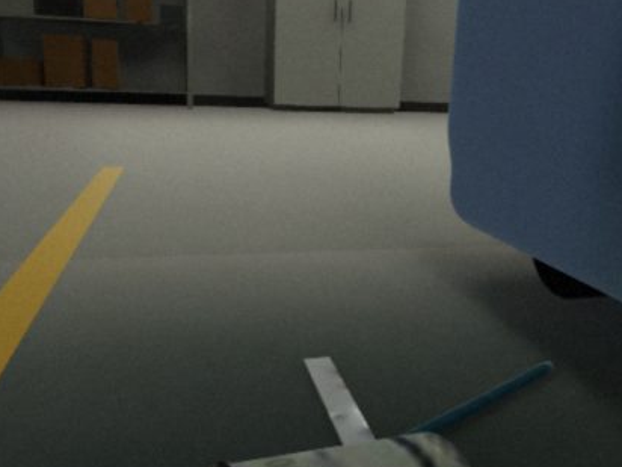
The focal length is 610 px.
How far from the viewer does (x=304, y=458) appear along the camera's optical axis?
0.23 metres

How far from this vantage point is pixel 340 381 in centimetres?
42.0

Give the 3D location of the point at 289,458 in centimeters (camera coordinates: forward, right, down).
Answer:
(22.6, -0.8, 8.3)

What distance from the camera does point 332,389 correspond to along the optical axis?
1.344 feet

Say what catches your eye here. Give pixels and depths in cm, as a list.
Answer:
- grey strip [344,428]: 36.4 cm

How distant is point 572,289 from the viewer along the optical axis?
58.8 centimetres

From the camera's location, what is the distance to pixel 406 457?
23.3 cm

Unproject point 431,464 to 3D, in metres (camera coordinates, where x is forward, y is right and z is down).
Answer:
(0.232, 0.046, 0.088)

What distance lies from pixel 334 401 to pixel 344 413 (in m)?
0.02

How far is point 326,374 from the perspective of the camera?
0.43 meters

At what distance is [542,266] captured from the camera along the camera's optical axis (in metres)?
0.64

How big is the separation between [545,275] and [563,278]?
0.101 feet

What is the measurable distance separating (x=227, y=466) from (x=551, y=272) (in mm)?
494

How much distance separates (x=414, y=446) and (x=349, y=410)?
147 millimetres

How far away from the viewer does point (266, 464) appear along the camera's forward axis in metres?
0.22
